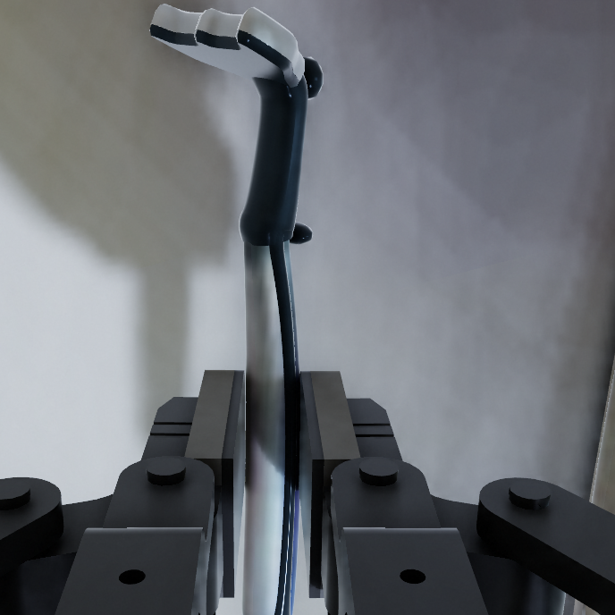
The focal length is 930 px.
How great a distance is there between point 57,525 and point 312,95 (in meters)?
0.07

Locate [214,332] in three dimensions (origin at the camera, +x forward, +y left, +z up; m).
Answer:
(0.196, 0.019, -0.005)

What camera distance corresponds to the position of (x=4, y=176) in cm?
18.4

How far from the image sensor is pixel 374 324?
197 millimetres

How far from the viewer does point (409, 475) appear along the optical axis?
0.12 meters

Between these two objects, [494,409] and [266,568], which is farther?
[494,409]

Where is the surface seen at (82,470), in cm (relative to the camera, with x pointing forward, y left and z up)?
(20.4, 5.0, -3.6)

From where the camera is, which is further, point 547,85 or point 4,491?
point 547,85

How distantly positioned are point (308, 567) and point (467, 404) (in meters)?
0.08

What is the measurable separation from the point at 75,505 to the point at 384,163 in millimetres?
97

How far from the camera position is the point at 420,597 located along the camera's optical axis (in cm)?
8.5

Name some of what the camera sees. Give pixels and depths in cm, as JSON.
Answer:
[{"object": "razor handle", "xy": [278, 182], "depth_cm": 14.3}]

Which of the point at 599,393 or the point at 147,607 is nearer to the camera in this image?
the point at 147,607

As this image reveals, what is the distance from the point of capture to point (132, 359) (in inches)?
7.74

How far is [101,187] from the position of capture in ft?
0.61

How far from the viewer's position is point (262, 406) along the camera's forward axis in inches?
6.08

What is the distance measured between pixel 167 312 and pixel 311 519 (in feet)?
0.26

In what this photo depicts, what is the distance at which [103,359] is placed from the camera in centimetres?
19.6
